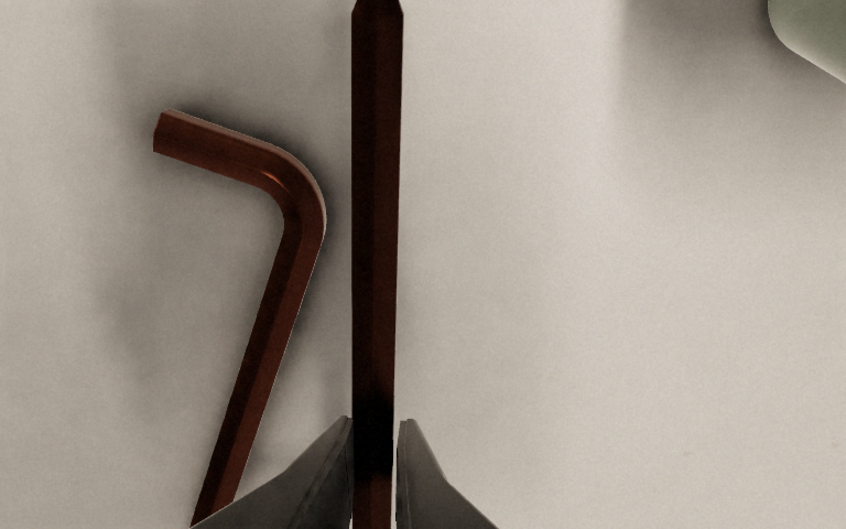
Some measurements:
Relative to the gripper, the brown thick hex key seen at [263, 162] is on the left.
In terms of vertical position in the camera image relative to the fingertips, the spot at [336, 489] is further down.
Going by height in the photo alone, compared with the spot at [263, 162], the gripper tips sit lower.
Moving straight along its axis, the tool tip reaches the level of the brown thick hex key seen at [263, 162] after 2.6 in.
